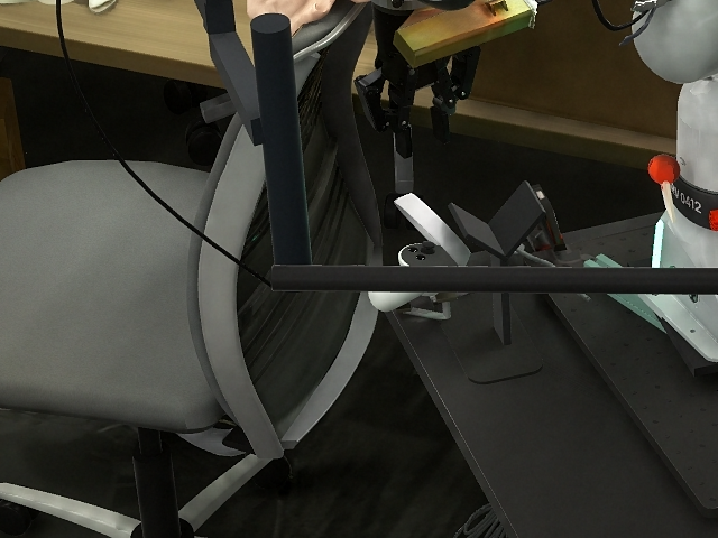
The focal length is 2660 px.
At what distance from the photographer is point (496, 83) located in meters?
3.24

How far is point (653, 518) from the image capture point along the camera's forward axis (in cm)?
252.3

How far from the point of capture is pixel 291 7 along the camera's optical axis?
9.197 feet

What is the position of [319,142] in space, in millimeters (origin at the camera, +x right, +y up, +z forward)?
(-49, 156, 3291)

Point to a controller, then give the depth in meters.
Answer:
[415,210], 2.718 meters

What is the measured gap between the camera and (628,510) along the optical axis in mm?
2535

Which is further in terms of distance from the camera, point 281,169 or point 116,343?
point 116,343

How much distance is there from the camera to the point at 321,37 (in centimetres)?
275.9

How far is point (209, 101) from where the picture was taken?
453.7 centimetres

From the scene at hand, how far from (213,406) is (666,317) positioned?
0.61 meters

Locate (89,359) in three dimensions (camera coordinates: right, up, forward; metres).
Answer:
(-0.316, -0.106, 3.114)

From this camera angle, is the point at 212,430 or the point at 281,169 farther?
the point at 212,430

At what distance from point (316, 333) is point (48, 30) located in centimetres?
61.2

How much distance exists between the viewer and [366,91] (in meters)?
2.60

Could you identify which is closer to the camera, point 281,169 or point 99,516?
point 281,169

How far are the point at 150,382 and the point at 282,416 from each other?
0.16m

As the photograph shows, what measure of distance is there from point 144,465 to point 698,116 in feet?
3.54

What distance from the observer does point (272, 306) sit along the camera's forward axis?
121.70 inches
